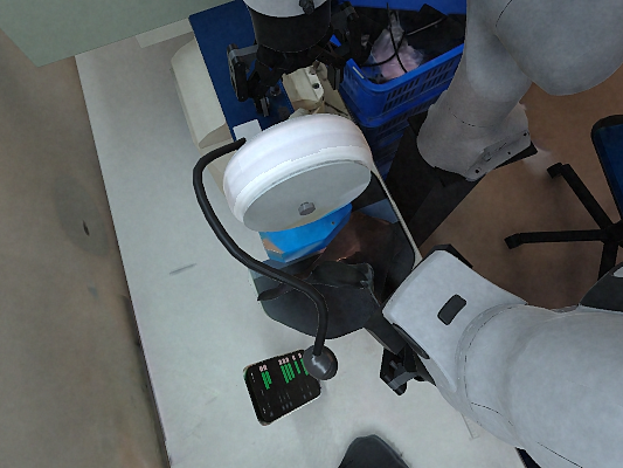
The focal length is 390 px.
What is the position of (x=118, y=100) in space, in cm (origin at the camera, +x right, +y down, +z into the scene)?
(-44.3, -30.7, 87.5)

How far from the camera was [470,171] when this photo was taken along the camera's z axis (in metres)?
0.80

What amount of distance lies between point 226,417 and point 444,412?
0.37m

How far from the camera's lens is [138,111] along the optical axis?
86.5 centimetres

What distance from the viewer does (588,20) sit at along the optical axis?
0.44 metres

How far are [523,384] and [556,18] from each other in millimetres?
437

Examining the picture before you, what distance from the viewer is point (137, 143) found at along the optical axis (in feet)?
2.75

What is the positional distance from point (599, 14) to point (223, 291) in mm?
657

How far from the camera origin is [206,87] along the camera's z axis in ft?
2.02

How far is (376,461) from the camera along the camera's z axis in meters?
0.63

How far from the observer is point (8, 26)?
1.584ft

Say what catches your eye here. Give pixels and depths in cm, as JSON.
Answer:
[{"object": "smartphone", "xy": [272, 397], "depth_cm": 54.8}]

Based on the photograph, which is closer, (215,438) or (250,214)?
(250,214)

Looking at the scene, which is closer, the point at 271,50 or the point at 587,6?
the point at 271,50

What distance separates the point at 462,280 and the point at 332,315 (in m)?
0.29

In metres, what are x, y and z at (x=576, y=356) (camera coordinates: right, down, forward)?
(0.119, 0.055, 0.184)

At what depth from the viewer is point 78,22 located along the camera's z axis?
515 mm

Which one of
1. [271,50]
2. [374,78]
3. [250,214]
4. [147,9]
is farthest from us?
[374,78]
